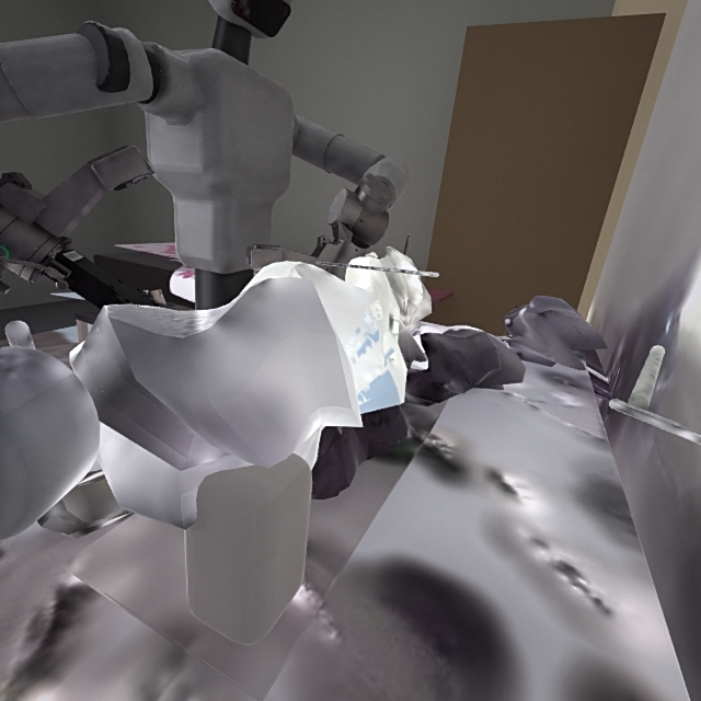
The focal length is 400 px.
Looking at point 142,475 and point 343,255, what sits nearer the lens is point 142,475.
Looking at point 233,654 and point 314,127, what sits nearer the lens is point 233,654.
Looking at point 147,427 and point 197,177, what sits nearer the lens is point 147,427.
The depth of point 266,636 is 10.5 in.
